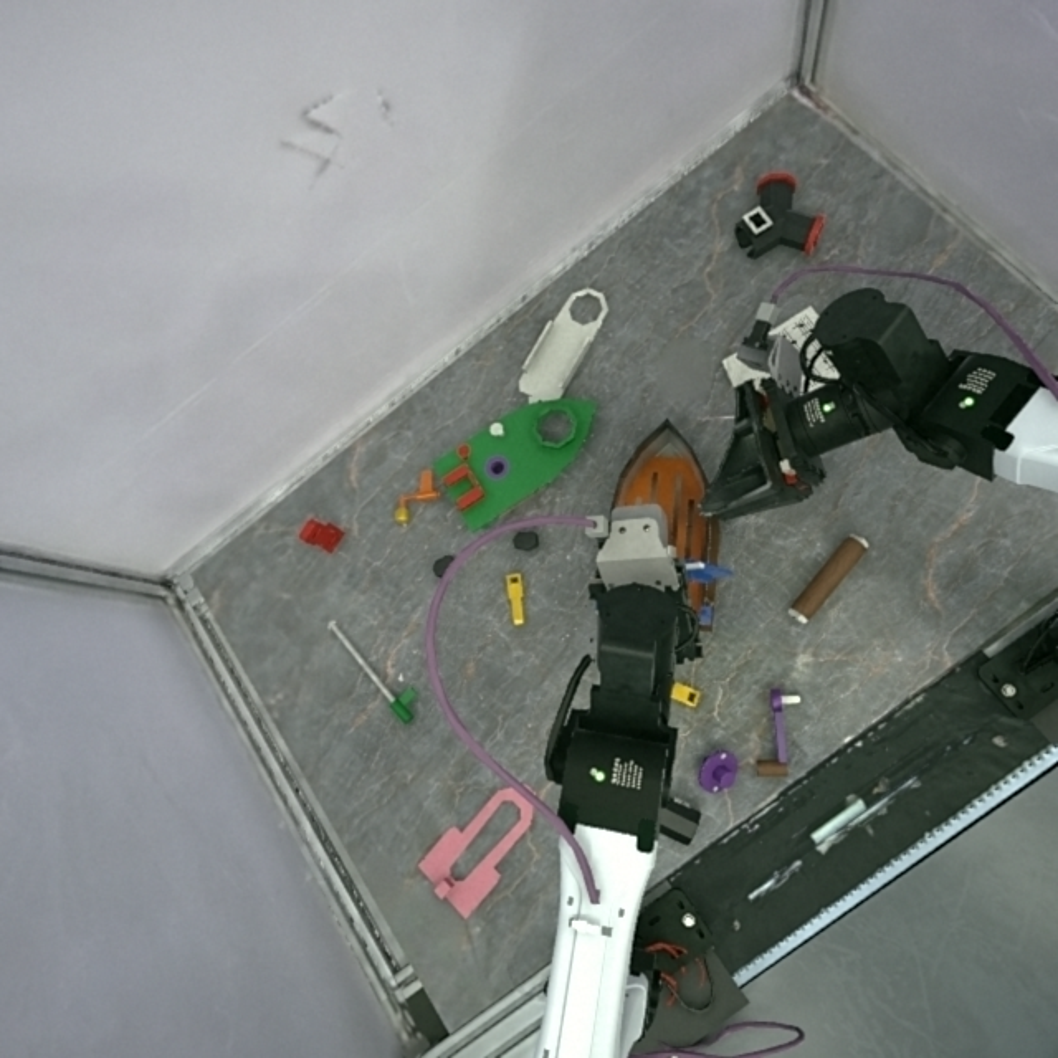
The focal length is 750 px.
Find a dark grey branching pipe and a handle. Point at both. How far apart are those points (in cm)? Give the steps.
Dark grey branching pipe: pixel (767, 223), depth ≈ 94.7 cm
Handle: pixel (820, 586), depth ≈ 87.6 cm
Offset across the image ≈ 45.2 cm
Depth offset = 94.7 − 87.6 = 7.1 cm
Straight-line distance = √(offset across the image² + depth offset²) = √(45.2² + 7.1²) = 45.8 cm
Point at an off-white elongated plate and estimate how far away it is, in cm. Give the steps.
Position in the image: (548, 379)
Opposite edges: (541, 334), (583, 358)
Size in the image = √((583 − 541)² + (358 − 334)²) = 48 px
Physical size ≈ 7.0 cm
Distance = focal length × physical size / size in the image = 750 × 7.0 / 48 = 109.4 cm
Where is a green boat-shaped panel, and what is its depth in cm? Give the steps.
Position in the image: (505, 437)
Opposite edges: (452, 500), (596, 405)
Size in the image = √((596 − 452)² + (500 − 405)²) = 173 px
Physical size ≈ 22.4 cm
Distance = focal length × physical size / size in the image = 750 × 22.4 / 173 = 97.1 cm
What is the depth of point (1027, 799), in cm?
80.8
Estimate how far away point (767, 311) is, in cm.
69.0
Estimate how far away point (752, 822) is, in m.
0.86
